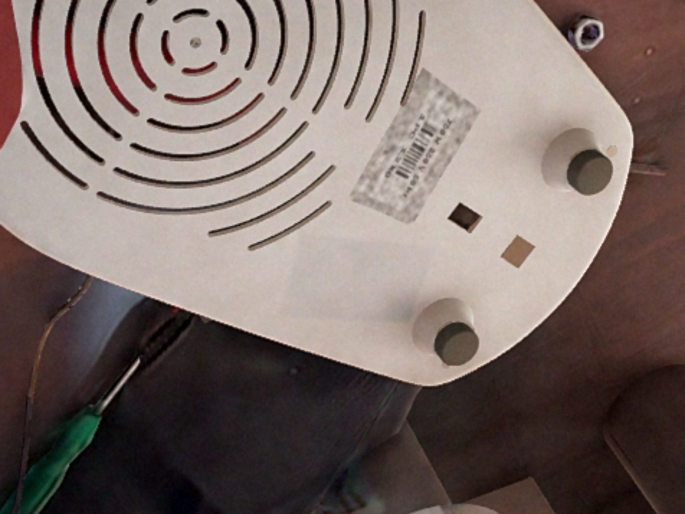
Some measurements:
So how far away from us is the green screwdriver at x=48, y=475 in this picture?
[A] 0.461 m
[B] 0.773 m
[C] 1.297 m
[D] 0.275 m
[A]
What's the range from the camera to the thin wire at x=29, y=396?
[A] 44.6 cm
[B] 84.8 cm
[A]
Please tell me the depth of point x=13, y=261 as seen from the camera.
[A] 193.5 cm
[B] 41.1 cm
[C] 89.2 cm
[B]
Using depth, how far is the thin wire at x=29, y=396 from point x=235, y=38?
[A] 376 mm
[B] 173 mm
[B]
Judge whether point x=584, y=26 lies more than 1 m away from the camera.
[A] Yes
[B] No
[B]
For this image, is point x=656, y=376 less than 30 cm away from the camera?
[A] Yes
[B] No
[B]
